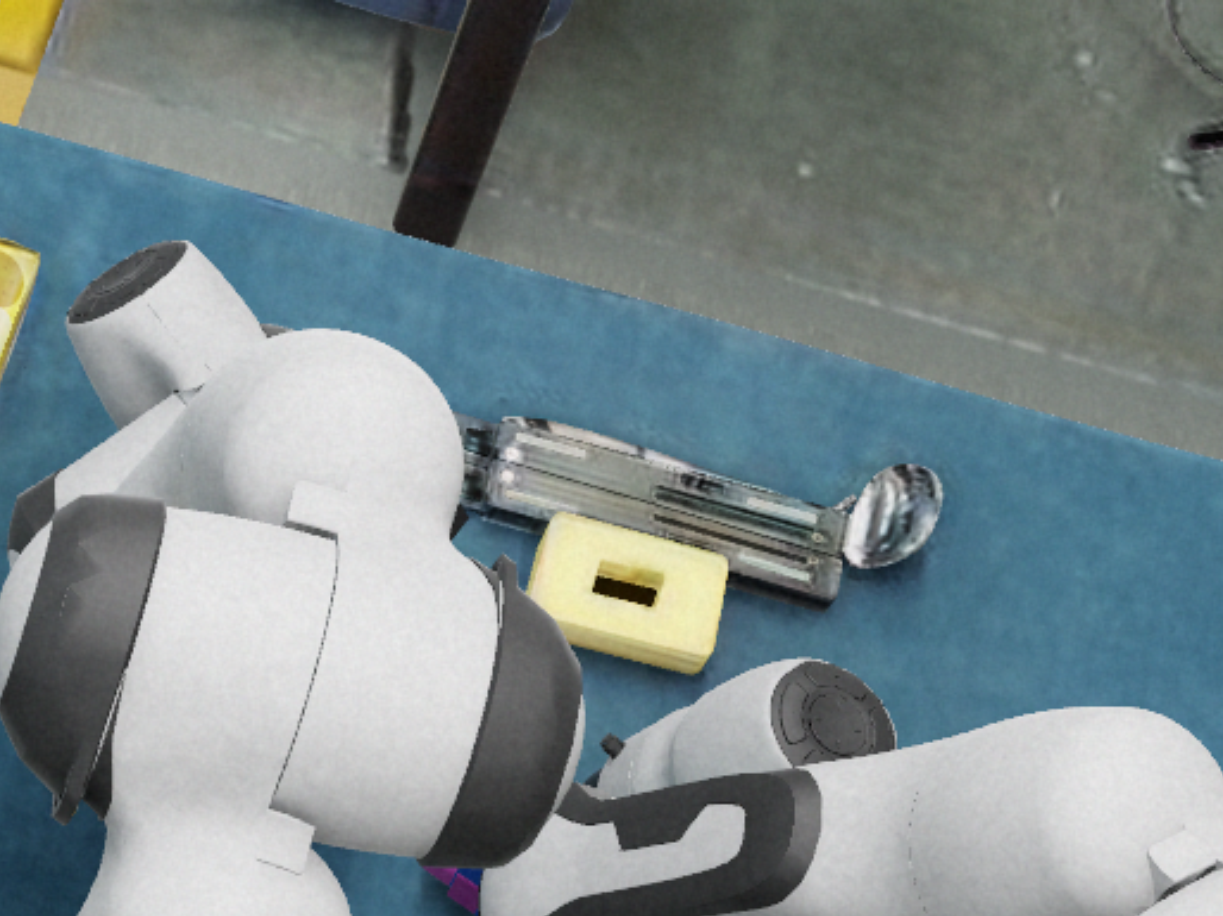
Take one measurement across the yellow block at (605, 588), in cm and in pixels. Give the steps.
Physical size ≈ 11.3 cm
Endpoints: (533, 569), (718, 618)
Size in pixels = sqrt((718 - 533)^2 + (618 - 569)^2) = 191 px
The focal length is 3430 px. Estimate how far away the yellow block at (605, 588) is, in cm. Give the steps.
Depth = focal length * physical size / size in pixels = 3430 * 11.3 / 191 = 202.9 cm
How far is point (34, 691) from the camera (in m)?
1.211
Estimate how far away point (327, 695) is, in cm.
121.9
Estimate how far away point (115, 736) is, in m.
1.213
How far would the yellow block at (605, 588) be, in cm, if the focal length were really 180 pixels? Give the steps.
Depth = focal length * physical size / size in pixels = 180 * 11.3 / 191 = 10.6 cm
